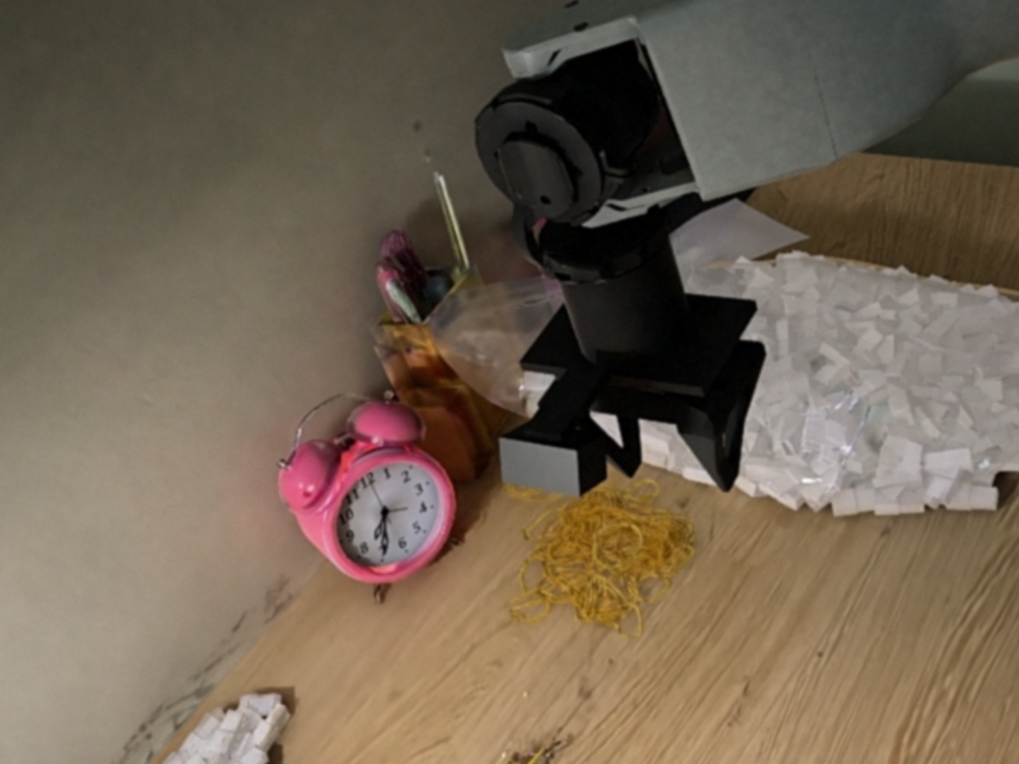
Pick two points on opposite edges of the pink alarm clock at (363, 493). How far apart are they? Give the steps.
True size ≈ 9.2 cm
Edges: (305, 534), (423, 452)
Size in the image = √((423 − 305)² + (534 − 452)²) = 144 px
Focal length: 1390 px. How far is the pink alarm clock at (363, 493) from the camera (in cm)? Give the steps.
Distance from the camera = focal length × true size / size in the image = 1390 × 9.2 / 144 = 88.8 cm
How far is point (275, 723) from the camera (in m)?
0.822
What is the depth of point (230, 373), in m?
0.852
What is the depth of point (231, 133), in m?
0.824
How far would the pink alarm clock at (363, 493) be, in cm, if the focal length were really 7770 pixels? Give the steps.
Distance from the camera = focal length × true size / size in the image = 7770 × 9.2 / 144 = 496.4 cm
